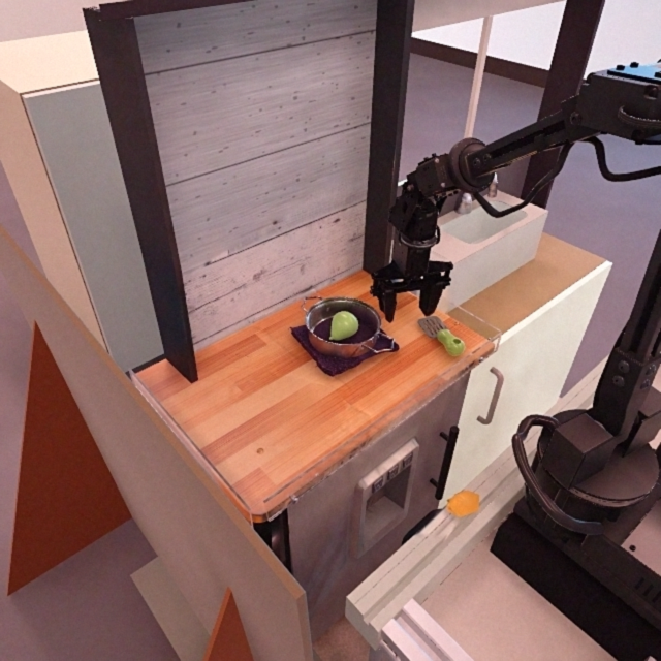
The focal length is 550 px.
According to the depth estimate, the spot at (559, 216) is 81.4 inches from the camera.
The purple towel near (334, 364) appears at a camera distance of 26.4 inches.
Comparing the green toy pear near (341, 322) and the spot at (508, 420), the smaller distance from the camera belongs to the green toy pear near (341, 322).
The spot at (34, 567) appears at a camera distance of 38.6 inches.
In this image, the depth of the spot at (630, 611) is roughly 18.2 inches.
